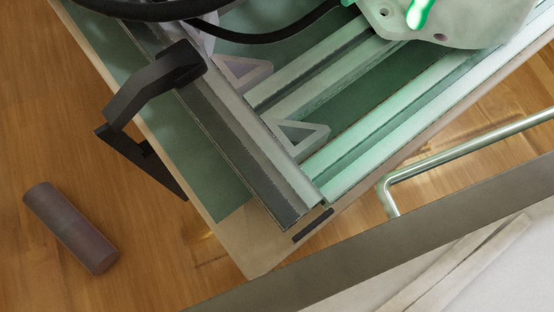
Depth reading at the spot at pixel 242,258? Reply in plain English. About 0.288 m.
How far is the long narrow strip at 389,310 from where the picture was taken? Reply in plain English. Roughly 0.306 m from the viewpoint.
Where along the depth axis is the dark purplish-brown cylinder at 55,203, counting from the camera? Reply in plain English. About 0.967 m.
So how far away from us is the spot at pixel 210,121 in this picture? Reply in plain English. Roughly 0.279 m.
